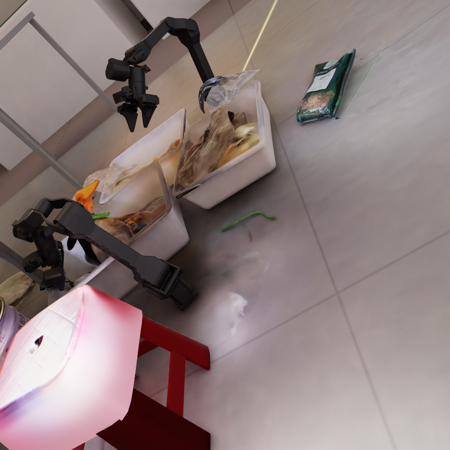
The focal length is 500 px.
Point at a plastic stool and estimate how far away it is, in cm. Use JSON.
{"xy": [81, 373], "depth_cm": 83.7}
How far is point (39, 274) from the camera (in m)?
1.73
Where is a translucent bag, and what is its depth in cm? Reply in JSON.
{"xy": [106, 175], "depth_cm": 186.6}
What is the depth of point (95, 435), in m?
0.88
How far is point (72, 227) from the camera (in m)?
1.22
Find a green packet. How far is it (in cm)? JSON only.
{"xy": [322, 102], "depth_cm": 149.2}
